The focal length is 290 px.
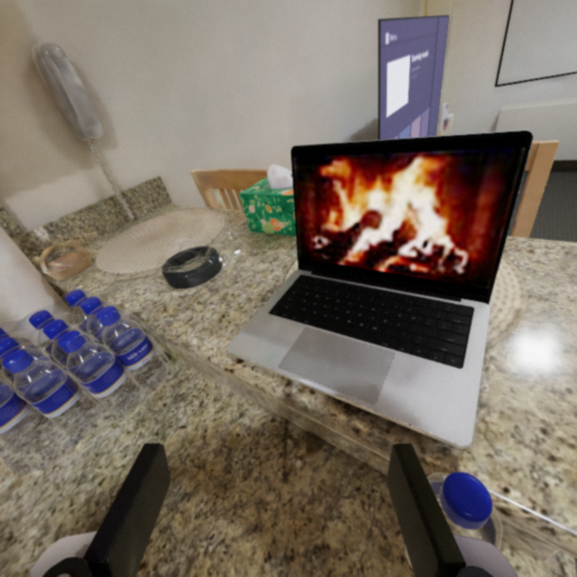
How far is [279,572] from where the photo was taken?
326 millimetres

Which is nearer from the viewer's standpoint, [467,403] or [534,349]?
[467,403]

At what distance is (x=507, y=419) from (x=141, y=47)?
4.352ft

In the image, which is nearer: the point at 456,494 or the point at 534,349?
the point at 456,494

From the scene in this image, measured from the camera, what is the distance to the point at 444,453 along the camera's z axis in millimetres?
285

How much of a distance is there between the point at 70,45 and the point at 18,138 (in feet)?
0.988

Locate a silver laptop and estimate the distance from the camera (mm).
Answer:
(407, 243), 432 mm

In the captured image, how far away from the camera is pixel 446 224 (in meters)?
0.395

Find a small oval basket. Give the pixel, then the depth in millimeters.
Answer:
(79, 260), 819 millimeters

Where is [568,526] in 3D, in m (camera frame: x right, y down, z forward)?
(0.221, 0.189, 0.231)

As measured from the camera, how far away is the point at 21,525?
414 millimetres

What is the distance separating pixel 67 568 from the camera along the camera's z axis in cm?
7.2

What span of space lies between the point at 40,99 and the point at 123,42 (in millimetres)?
327

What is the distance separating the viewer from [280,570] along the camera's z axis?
0.327 m

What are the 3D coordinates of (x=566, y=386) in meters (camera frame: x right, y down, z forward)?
(0.300, 0.105, 0.314)

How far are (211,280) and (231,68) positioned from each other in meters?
1.118

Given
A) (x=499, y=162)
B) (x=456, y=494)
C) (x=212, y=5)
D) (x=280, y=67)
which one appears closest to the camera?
(x=456, y=494)

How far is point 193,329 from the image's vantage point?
50.2 cm

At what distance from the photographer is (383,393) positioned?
0.327m
